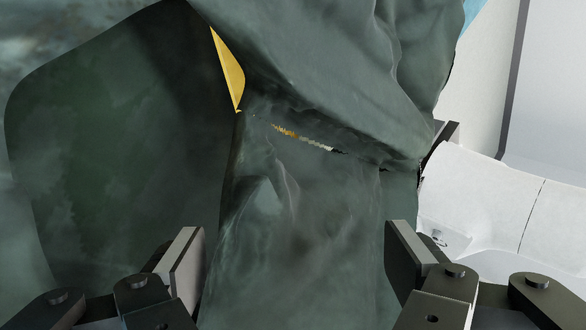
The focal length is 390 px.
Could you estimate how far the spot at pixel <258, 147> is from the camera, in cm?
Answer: Approximately 16.5cm.
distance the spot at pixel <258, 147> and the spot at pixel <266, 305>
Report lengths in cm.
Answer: ~6.4cm
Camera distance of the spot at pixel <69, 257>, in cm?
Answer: About 19.4cm.
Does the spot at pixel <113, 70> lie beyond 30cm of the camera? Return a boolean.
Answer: false
